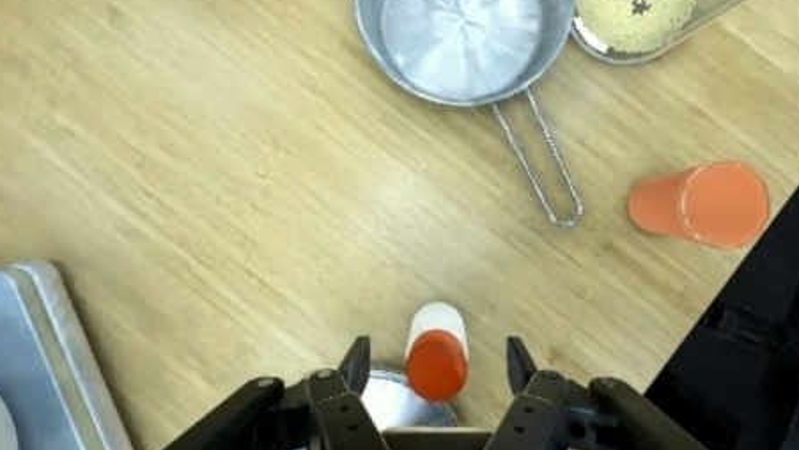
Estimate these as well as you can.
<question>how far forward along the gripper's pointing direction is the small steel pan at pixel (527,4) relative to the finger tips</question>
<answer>3.0 cm from the fingertips.</answer>
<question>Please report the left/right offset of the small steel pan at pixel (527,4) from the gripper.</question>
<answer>5.4 cm to the right or so.</answer>
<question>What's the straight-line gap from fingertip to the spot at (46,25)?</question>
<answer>It measures 30.9 cm.</answer>
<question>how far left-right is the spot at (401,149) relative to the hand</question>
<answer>2.4 cm to the left, roughly.</answer>
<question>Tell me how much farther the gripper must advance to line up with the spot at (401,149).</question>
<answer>Estimated 3.0 cm.</answer>
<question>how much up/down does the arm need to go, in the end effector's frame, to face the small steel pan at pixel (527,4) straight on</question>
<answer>20.1 cm up in the tool frame.</answer>
